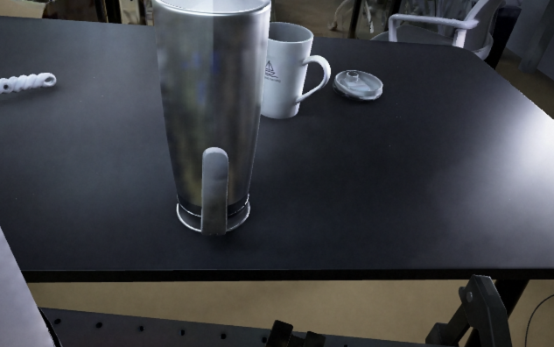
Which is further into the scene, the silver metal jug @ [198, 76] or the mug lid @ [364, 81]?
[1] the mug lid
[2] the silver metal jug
[1]
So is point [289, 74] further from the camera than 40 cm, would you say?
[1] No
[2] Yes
[2]
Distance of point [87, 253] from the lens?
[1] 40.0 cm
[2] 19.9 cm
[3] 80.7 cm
[1]
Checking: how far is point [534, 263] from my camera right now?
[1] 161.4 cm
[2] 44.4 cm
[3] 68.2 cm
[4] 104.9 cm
[2]
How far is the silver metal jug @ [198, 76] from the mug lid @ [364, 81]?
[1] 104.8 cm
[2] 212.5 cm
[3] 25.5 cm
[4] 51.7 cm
[4]
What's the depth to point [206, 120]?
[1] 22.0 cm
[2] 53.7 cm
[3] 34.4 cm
[3]
